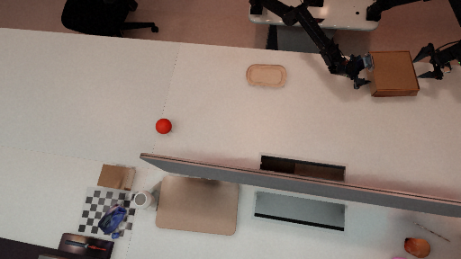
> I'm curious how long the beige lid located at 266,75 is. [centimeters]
20.7 cm.
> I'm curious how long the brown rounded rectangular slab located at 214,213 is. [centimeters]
35.3 cm.
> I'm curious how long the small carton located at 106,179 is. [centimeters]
14.5 cm.
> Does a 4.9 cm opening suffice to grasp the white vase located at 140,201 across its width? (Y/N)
N.
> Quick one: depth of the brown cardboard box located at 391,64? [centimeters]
118.1 cm.
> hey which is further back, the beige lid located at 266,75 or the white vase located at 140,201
The beige lid.
